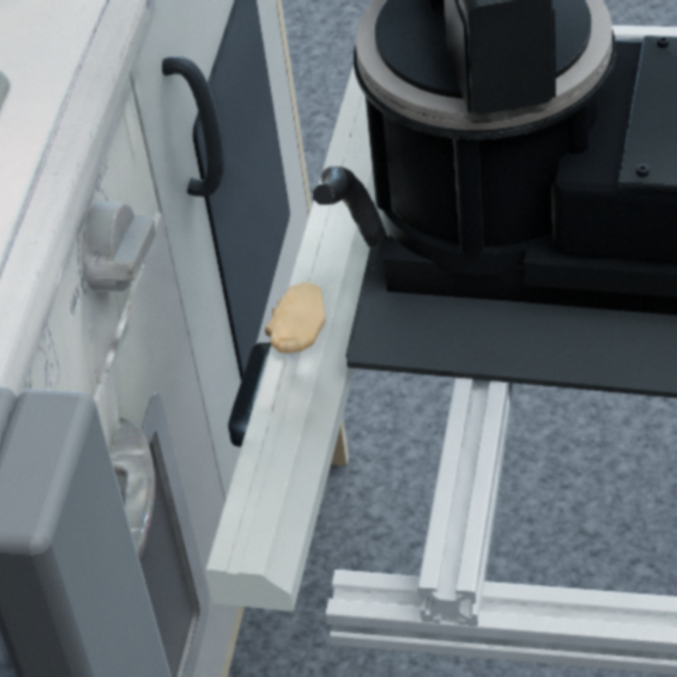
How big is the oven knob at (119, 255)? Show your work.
Actual size ≈ 4.0 cm
Edges: (119, 203), (119, 291)
Size in the image = 291 - 203 = 88 px
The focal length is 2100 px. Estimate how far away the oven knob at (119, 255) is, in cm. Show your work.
Distance from the camera = focal length · actual size / size in the image = 2100 · 4.0 / 88 = 95.5 cm
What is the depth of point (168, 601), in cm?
110.7
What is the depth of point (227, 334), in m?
1.21
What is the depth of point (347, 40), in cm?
196.3
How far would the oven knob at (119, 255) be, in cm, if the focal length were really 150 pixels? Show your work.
Distance from the camera = focal length · actual size / size in the image = 150 · 4.0 / 88 = 6.8 cm
